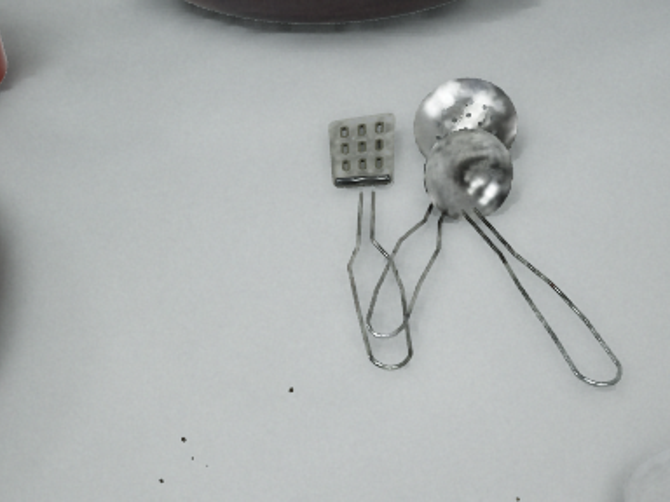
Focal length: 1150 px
| the metal utensil at pixel (337, 140) vs the surface at (47, 387) farther | metal utensil at pixel (337, 140) |
| camera-to-surface at (669, 192) distance (centimeters) | 48.8 |
| the surface at (431, 494) depth from viewpoint (centimeters) | 38.1 |
| distance camera to the small steel ladle at pixel (466, 192) (centimeters) | 48.8 |
